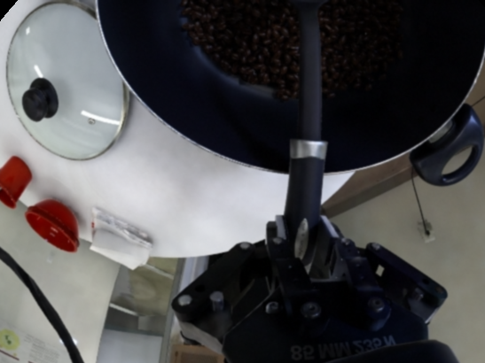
### How far would the fingers have to move in a straight line to touch the white folded towel at (111, 247)?
Options: 162.8 cm | 43.0 cm | 83.7 cm | 22.1 cm
43.0 cm

### Say how far the tool tip is from the coffee beans at (356, 85).
Options: 15.2 cm | 24.3 cm
15.2 cm

### Along the approach direction, how far is the white folded cloths at (106, 220) past the fingertips?
Options: 32.7 cm | 18.7 cm
18.7 cm

### Give the horizontal offset in the image from the fingertips to the white folded cloths at (106, 220).
Options: 35.2 cm left | 35.2 cm right
35.2 cm left

